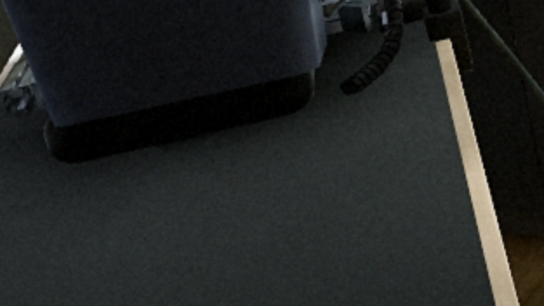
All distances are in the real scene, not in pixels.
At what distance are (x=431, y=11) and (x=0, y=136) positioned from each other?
0.537 meters

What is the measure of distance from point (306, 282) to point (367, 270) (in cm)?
5.2

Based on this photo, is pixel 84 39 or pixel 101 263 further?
pixel 84 39

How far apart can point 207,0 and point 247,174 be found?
19.8cm

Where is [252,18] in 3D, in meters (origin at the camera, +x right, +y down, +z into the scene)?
(-0.020, -0.142, 1.613)

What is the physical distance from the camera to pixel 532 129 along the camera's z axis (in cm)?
280.3

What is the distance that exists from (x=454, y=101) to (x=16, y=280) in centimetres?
48.2

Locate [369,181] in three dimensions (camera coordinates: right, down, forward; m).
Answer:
(0.092, 0.027, 1.447)

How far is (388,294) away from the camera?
123.0 centimetres

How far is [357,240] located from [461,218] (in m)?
0.092

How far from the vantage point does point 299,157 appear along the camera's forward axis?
1548 mm

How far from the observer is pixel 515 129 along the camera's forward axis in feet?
9.260

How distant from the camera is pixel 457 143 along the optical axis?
1.478m

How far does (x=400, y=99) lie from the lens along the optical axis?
1.626m

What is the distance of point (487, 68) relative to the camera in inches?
110.12

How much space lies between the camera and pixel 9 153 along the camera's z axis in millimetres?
1787

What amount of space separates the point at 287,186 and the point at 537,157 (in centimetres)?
142.0

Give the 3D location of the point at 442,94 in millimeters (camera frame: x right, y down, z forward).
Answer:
(179, -61, 1609)

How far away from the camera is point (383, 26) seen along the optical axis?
1.869 metres
